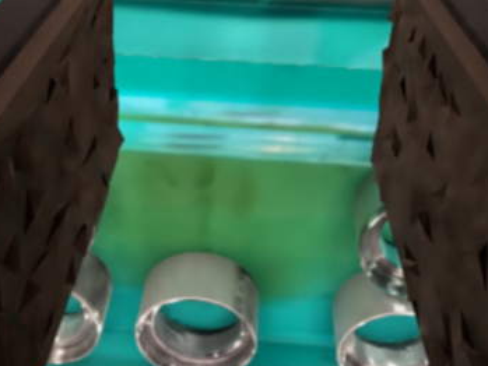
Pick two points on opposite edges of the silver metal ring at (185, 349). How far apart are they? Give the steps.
Actual size ~ 6.9 cm
Edge pixels: (138, 313), (257, 318)
Size in pixels = sqrt((257 - 138)**2 + (318 - 313)**2) = 119 px
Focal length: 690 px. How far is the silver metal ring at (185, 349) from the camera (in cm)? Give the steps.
Distance = focal length * actual size / size in pixels = 690 * 6.9 / 119 = 40.0 cm
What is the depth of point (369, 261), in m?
0.365
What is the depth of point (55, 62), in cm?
5.5
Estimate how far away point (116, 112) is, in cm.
8.3
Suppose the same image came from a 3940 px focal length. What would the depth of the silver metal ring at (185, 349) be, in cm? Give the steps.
Distance = focal length * actual size / size in pixels = 3940 * 6.9 / 119 = 228.5 cm
